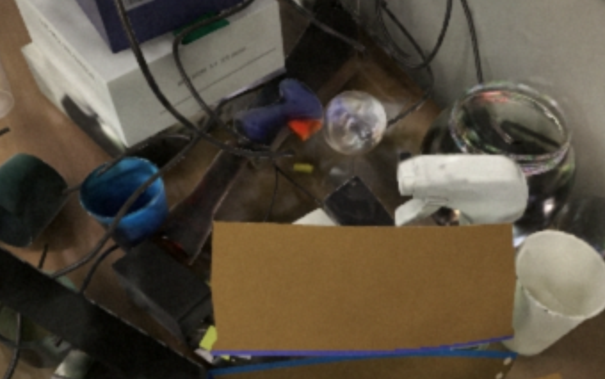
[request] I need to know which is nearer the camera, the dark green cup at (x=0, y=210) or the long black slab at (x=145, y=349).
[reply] the long black slab
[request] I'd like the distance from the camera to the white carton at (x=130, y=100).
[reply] 66.2cm
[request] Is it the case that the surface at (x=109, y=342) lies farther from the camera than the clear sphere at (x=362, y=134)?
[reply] no
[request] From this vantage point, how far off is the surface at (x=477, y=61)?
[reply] 73.4cm
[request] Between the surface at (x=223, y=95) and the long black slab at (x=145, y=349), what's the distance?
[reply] 31.2cm
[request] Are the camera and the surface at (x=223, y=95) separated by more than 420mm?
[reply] yes
